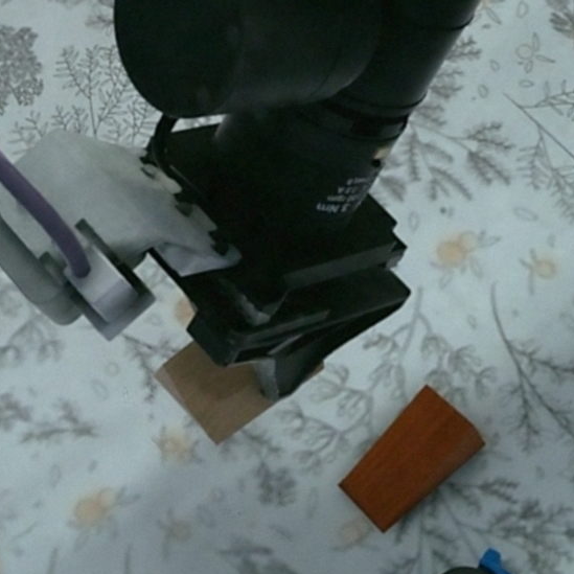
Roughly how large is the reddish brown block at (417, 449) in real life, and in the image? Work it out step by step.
True size ≈ 6.0 cm
Edges: (357, 507), (458, 411)
Size in pixels = sqrt((458 - 357)^2 + (507 - 411)^2) = 139 px
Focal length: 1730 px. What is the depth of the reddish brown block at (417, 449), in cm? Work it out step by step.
Distance from the camera = focal length * true size / size in pixels = 1730 * 6.0 / 139 = 74.7 cm
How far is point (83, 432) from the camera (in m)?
0.780
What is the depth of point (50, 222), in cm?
51.9
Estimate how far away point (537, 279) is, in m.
0.780
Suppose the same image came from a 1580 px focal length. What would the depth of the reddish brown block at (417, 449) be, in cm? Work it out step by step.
Distance from the camera = focal length * true size / size in pixels = 1580 * 6.0 / 139 = 68.2 cm
